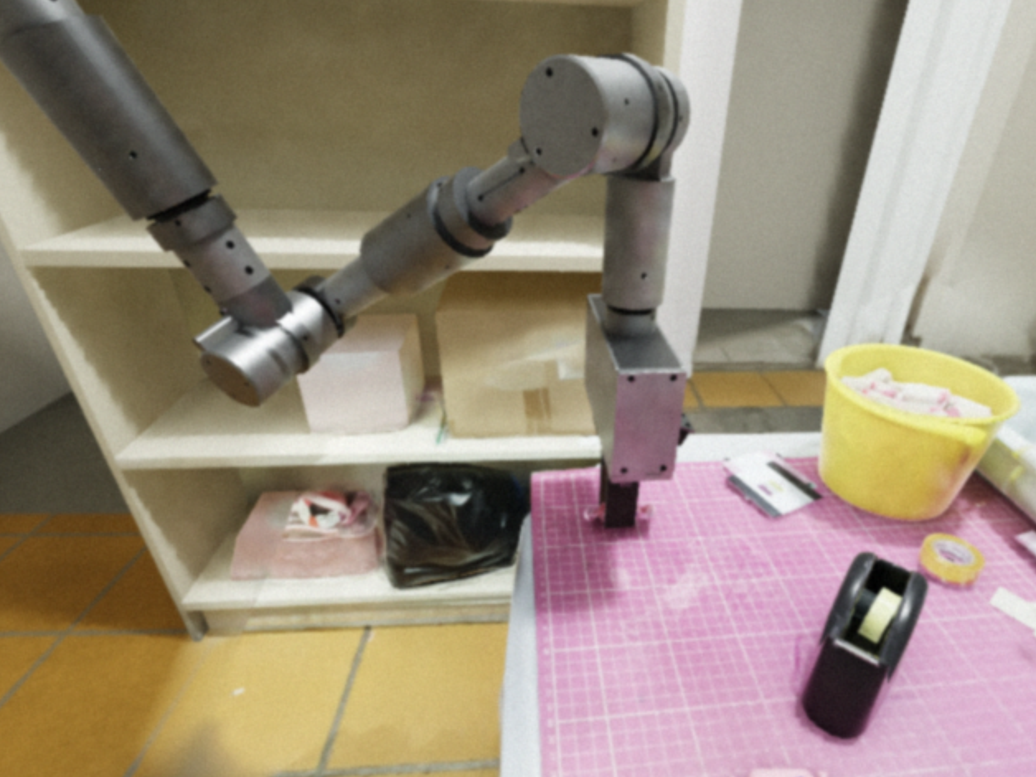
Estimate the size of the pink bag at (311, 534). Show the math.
True size ≈ 26.5 cm
Endpoints: (237, 536), (372, 533)
Apparent size = √((372 - 237)² + (536 - 533)²) = 135 px
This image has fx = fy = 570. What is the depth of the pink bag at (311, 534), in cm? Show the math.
Distance = focal length · true size / apparent size = 570 · 26.5 / 135 = 111.9 cm
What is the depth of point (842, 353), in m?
0.567
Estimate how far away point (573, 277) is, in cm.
113.9
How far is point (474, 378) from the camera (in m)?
1.026
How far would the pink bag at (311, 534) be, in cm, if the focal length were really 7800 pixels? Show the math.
Distance = focal length · true size / apparent size = 7800 · 26.5 / 135 = 1531.1 cm
